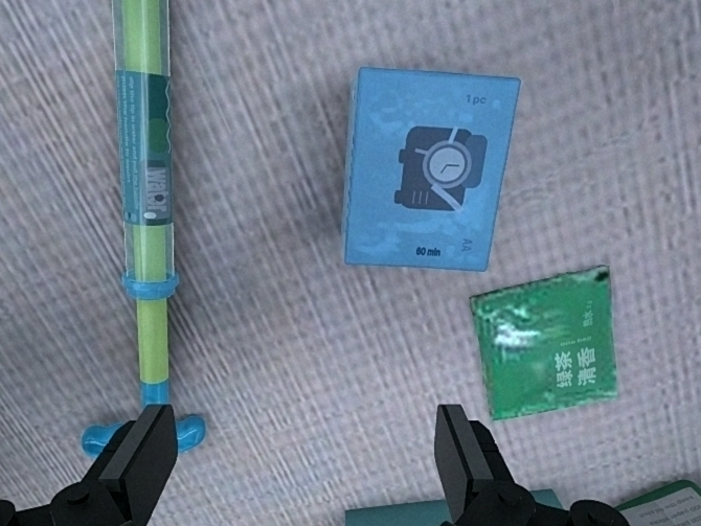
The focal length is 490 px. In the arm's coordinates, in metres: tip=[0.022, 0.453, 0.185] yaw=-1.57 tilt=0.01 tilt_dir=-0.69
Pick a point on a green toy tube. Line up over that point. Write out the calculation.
Green toy tube: at (153, 141)
Spot straight below the gripper: (319, 276)
Gap right in the image: about -0.087 m
Gap up in the image: about 0.084 m
Image right, in the arm's axes = (cos(yaw), sin(yaw)) = (cos(-1.57), sin(-1.57)) = (0.001, -1.000)
Image up, in the arm's axes = (-sin(yaw), cos(yaw)) = (1.000, 0.001)
Move = gap right * image right + gap up * image up = -0.087 * (0.001, -1.000) + 0.084 * (1.000, 0.001) = (0.084, 0.087) m
New position = tip + move = (0.022, 0.453) + (0.084, 0.087) = (0.106, 0.540) m
Distance to move = sqrt(0.084^2 + 0.087^2) = 0.121 m
Lined up already (within 0.02 m)? 0.121 >= 0.02, so no
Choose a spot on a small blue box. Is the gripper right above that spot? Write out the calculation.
Small blue box: at (432, 199)
Spot straight below the gripper: (319, 276)
Gap right in the image: about 0.054 m
Gap up in the image: about 0.061 m
Image right, in the arm's axes = (cos(yaw), sin(yaw)) = (cos(-1.57), sin(-1.57)) = (0.001, -1.000)
Image up, in the arm's axes = (-sin(yaw), cos(yaw)) = (1.000, 0.001)
Move = gap right * image right + gap up * image up = 0.054 * (0.001, -1.000) + 0.061 * (1.000, 0.001) = (0.061, -0.054) m
New position = tip + move = (0.022, 0.453) + (0.061, -0.054) = (0.083, 0.399) m
Distance to move = sqrt(0.061^2 + (-0.054)^2) = 0.081 m
Lined up (within 0.02 m)? 0.081 >= 0.02, so no
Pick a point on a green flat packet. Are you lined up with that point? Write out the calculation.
Green flat packet: at (527, 371)
Spot straight below the gripper: (319, 276)
Gap right in the image: about 0.142 m
Gap up in the image: about -0.066 m
Image right, in the arm's axes = (cos(yaw), sin(yaw)) = (cos(-1.57), sin(-1.57)) = (0.001, -1.000)
Image up, in the arm's axes = (-sin(yaw), cos(yaw)) = (1.000, 0.001)
Move = gap right * image right + gap up * image up = 0.142 * (0.001, -1.000) + (-0.066) * (1.000, 0.001) = (-0.066, -0.142) m
New position = tip + move = (0.022, 0.453) + (-0.066, -0.142) = (-0.044, 0.311) m
Distance to move = sqrt((-0.066)^2 + (-0.142)^2) = 0.157 m
Lined up (within 0.02 m)? 0.157 >= 0.02, so no
